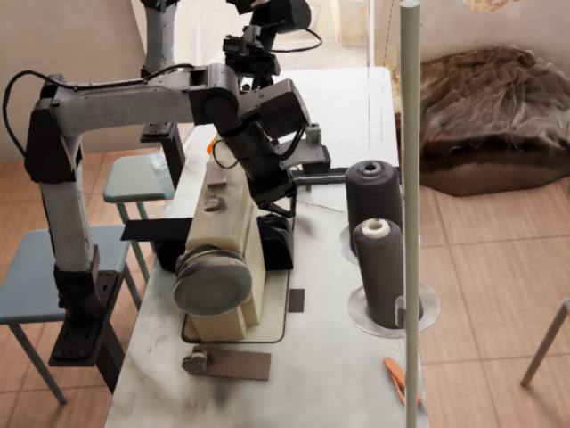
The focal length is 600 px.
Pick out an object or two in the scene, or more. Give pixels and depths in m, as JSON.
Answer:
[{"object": "sewing machine handwheel", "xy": [212, 267], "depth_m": 0.891}, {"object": "thread stand", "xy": [410, 127], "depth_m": 0.549}, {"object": "orange thread snips", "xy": [395, 375], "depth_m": 0.969}]

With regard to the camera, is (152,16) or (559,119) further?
(559,119)

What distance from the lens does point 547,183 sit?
8.102ft

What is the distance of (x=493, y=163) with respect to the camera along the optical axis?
2.394 metres

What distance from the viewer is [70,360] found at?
1.049 meters

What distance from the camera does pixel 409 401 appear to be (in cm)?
83.0

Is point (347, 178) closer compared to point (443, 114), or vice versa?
point (347, 178)

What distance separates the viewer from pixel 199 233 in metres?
0.942

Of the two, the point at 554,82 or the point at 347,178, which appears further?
the point at 554,82

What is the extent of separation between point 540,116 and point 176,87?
204.7 cm

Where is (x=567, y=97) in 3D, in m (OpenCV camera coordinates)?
(1.152, -0.474, 2.460)

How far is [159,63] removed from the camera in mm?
1438

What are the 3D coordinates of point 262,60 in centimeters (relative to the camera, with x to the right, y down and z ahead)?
(-4.3, -29.3, 115.0)

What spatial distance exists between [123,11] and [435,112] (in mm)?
1374

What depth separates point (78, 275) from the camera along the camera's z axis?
100.3 centimetres

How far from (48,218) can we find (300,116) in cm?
42.5

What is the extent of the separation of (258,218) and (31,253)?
3.207ft

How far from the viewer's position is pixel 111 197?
2009mm
